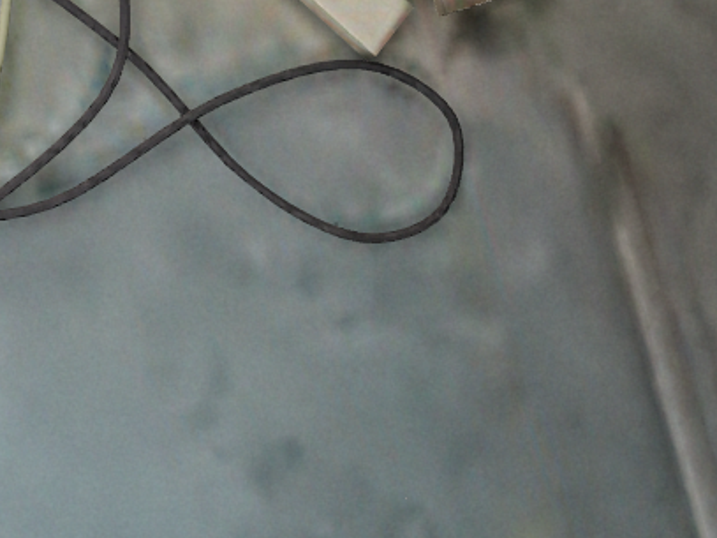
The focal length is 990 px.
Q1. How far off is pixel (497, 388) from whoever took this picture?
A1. I'd estimate 0.702 meters.

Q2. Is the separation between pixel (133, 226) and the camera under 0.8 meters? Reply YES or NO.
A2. YES.

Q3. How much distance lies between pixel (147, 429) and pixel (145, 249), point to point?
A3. About 0.118 meters apart.

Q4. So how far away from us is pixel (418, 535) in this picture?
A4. 0.701 meters or so.

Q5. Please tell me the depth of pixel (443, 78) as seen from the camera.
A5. Its depth is about 0.659 meters.

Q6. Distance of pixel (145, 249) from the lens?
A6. Pixel (145, 249) sits about 0.618 meters away.

